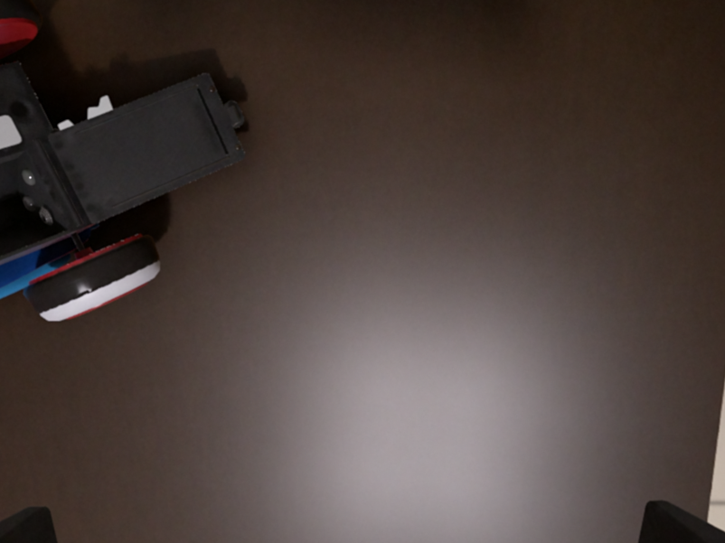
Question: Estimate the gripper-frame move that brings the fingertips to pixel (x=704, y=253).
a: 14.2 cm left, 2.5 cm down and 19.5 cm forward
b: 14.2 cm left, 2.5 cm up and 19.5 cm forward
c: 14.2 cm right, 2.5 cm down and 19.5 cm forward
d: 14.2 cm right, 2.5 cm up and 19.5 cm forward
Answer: c: 14.2 cm right, 2.5 cm down and 19.5 cm forward

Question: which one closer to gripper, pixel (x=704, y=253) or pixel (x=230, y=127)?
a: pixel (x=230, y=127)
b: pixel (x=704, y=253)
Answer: a: pixel (x=230, y=127)

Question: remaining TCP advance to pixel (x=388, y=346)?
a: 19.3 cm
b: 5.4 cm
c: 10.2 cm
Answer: a: 19.3 cm

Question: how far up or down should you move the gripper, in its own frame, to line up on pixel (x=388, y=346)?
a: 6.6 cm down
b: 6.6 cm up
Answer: a: 6.6 cm down

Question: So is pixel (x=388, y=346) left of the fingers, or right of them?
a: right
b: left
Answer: a: right

